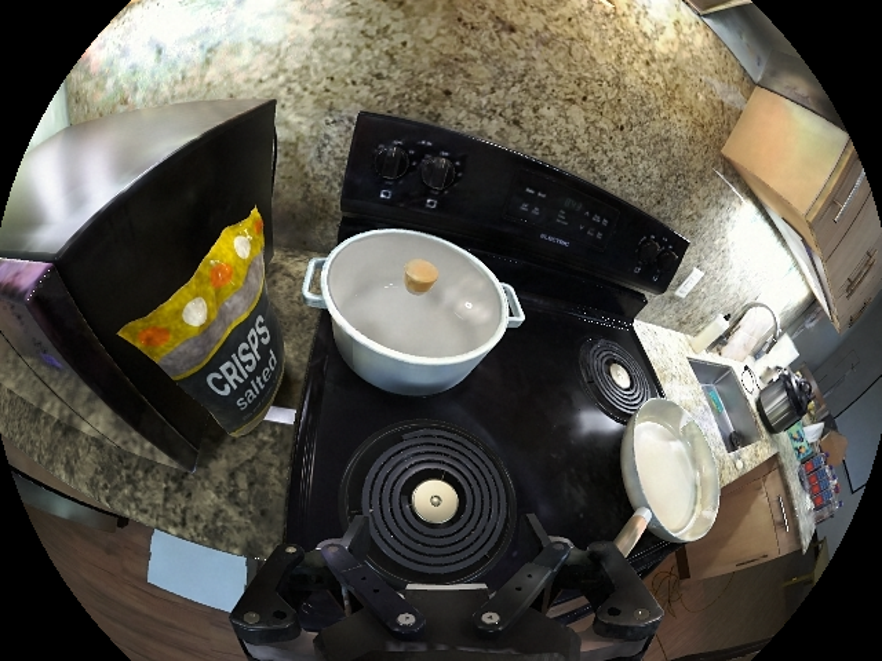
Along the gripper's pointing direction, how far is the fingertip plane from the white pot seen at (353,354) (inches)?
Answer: approximately 7.5 in
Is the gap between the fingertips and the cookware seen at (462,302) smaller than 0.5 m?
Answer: yes
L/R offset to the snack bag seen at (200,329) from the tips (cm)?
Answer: 19.9 cm left
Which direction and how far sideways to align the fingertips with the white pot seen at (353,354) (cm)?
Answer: 10.7 cm left
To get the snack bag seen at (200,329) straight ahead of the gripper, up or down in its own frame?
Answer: up
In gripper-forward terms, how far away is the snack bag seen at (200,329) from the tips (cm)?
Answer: approximately 2.7 cm
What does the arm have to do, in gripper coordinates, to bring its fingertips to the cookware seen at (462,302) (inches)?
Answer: 1.0 in right; 6.9 in up; 8.5 in forward
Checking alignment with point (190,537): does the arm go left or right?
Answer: left
